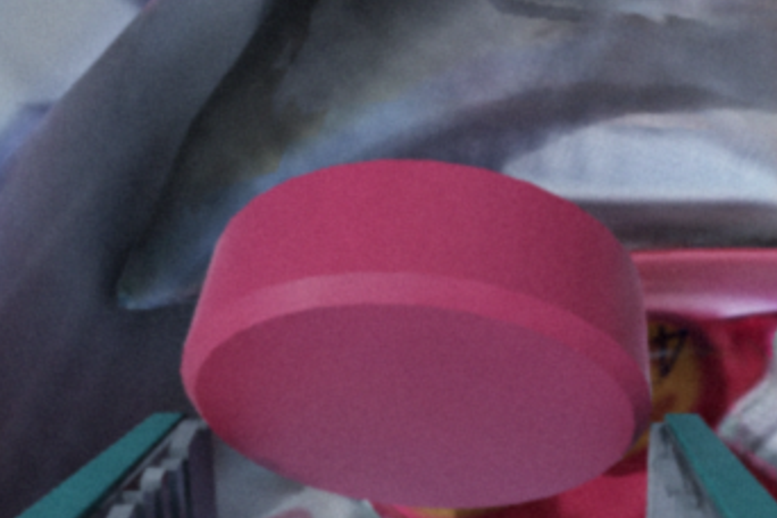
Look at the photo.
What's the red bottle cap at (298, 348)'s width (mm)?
45 millimetres.

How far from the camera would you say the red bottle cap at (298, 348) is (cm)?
8.2 centimetres.

